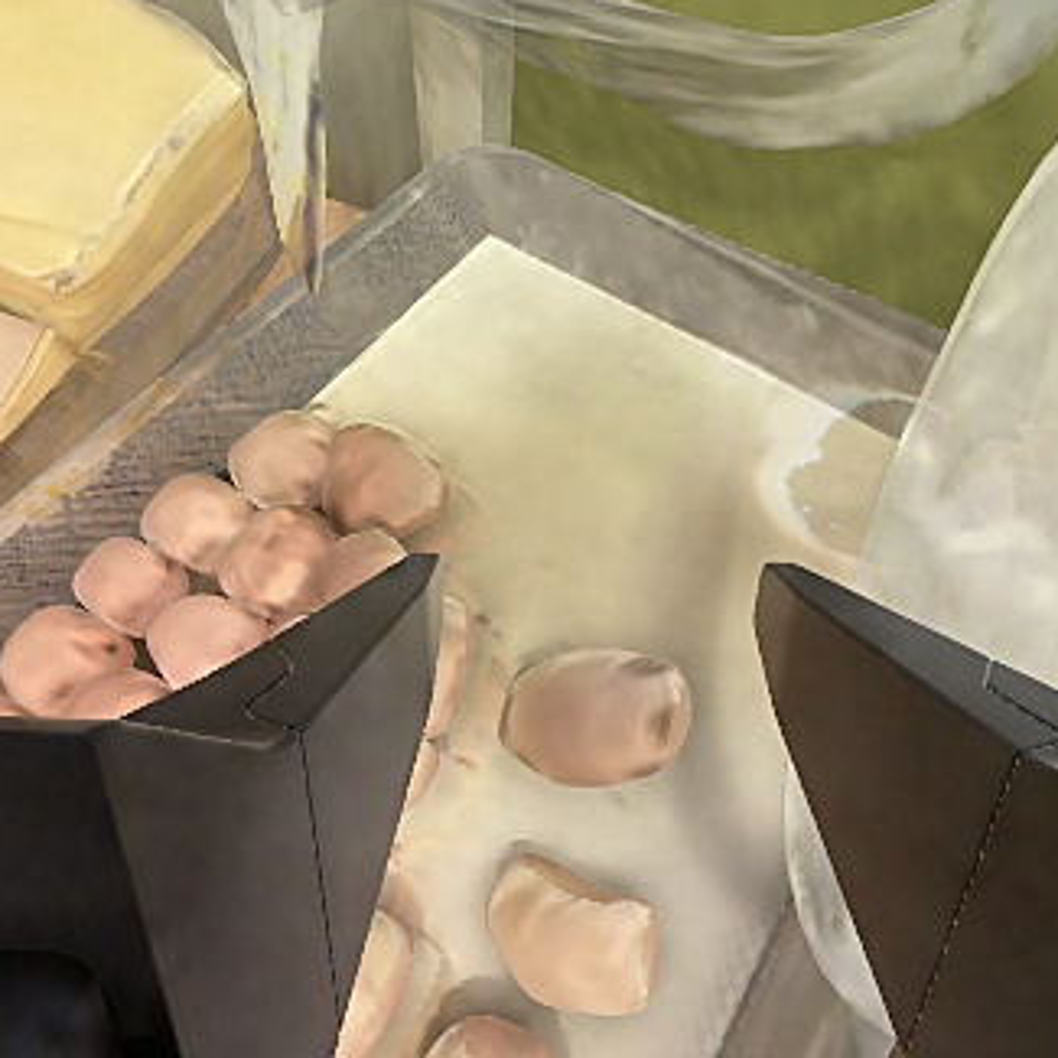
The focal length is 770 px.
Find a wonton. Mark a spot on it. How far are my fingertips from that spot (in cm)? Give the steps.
Where the fingertips would meet: pixel (600, 593), depth ≈ 11.1 cm
Wonton: pixel (532, 903), depth ≈ 18.4 cm
Ahead = object depth − fingertip depth = 18.4 − 11.1 = 7.3 cm
Right of the fingertips ≈ -0.8 cm
Down from the fingertips ≈ 8.0 cm
Distance = √(ahead² + right² + down²) = √(7.3² + (-0.8)² + 8.0²) = 10.9 cm
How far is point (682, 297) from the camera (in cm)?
27.9
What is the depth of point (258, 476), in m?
0.232
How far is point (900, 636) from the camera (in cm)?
8.0
